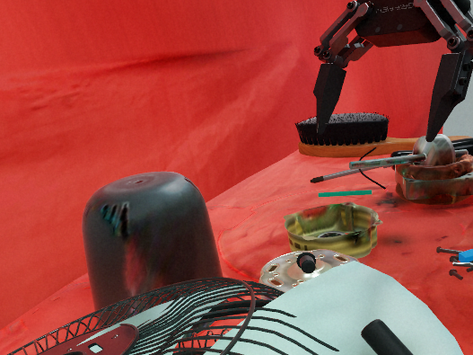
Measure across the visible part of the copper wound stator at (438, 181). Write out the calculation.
True size ~ 3.9 cm
Endpoints: (436, 166), (441, 204)
Size in pixels = sqrt((441 - 436)**2 + (204 - 166)**2) = 38 px
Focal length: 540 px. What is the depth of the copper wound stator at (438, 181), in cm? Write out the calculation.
Depth = focal length * true size / size in pixels = 540 * 3.9 / 38 = 55.4 cm
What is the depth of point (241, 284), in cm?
25.9
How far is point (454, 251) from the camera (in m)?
0.442
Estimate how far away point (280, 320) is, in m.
0.208
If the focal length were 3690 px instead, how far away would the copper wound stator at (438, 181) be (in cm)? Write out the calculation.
Depth = focal length * true size / size in pixels = 3690 * 3.9 / 38 = 378.7 cm
